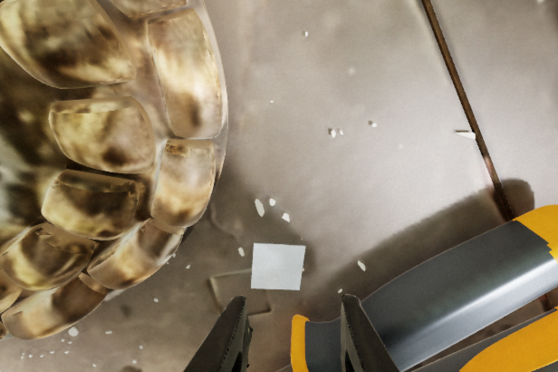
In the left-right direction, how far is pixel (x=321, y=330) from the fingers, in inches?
0.4 right
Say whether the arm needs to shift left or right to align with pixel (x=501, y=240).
right
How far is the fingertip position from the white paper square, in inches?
0.6
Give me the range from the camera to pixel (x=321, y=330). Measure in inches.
4.2
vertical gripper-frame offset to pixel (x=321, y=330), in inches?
0.9 down
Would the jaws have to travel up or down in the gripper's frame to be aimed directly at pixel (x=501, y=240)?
up
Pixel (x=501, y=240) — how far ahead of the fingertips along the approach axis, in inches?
0.4
